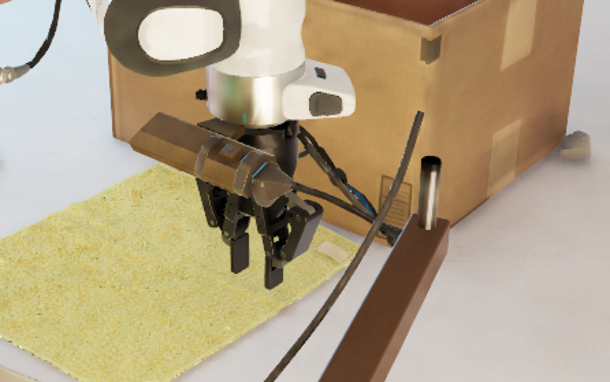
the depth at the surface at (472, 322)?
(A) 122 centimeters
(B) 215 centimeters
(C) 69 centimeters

(A)

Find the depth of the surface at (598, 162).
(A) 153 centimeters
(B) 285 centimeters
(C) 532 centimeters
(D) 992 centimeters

(A)

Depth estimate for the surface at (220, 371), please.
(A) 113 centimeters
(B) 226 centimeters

(A)

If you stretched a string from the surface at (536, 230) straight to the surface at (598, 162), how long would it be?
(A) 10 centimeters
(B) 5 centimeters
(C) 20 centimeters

(C)

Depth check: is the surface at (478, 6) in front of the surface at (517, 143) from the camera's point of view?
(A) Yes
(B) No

(A)

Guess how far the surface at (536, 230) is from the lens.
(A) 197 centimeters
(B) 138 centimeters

(B)

